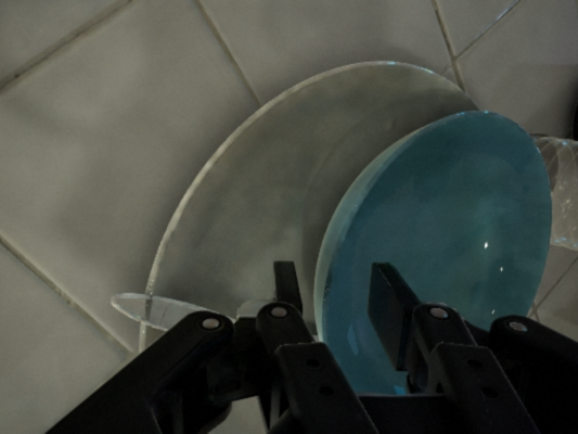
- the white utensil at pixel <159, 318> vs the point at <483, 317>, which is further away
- The point at <483, 317>.
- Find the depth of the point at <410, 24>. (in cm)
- Around 23.5 cm.
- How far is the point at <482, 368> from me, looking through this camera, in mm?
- Around 98 mm.
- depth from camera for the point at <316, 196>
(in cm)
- Around 21.9 cm.
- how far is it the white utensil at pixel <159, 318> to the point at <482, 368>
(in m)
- Around 0.109 m.
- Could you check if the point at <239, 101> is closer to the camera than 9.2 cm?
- No.
